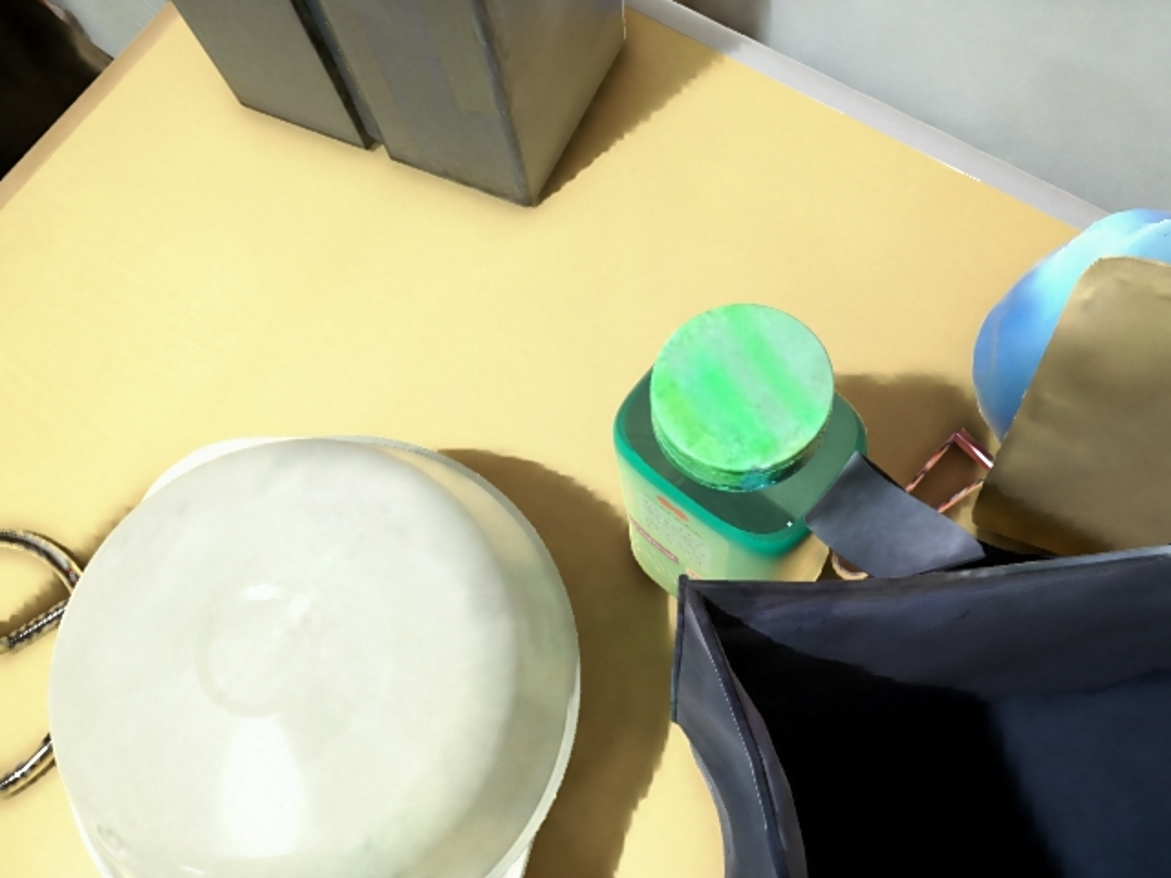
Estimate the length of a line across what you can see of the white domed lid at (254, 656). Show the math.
Real size ≈ 19.0 cm
Opposite edges: (51, 656), (580, 656)
Size in pixels = 580 - 51 = 529 px
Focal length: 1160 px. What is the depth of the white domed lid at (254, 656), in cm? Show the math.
Depth = focal length * real size / size in pixels = 1160 * 19.0 / 529 = 41.7 cm
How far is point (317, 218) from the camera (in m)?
0.639
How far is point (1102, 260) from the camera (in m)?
0.348
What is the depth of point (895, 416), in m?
0.564
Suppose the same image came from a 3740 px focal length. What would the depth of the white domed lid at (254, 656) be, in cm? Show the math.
Depth = focal length * real size / size in pixels = 3740 * 19.0 / 529 = 134.3 cm
